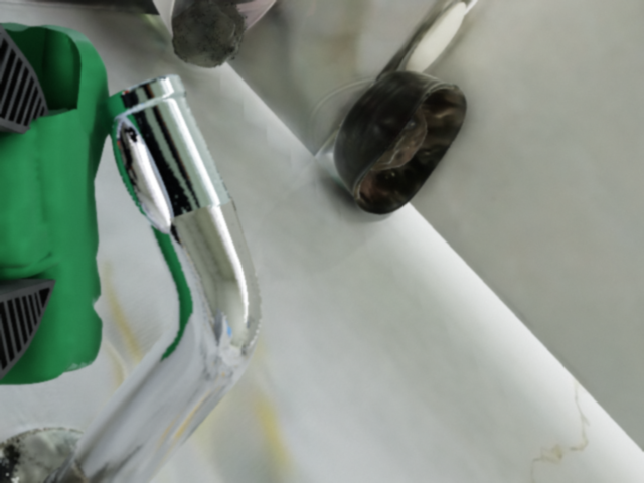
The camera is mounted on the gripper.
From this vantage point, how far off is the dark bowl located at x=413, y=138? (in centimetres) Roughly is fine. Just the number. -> 55
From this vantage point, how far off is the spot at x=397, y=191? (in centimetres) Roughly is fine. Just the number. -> 59
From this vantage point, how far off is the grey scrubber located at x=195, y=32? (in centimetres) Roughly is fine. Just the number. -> 49
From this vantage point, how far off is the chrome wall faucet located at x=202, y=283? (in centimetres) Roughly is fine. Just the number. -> 20
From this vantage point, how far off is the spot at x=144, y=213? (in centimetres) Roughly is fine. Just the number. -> 19
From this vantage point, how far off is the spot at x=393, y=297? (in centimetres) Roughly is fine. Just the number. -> 50
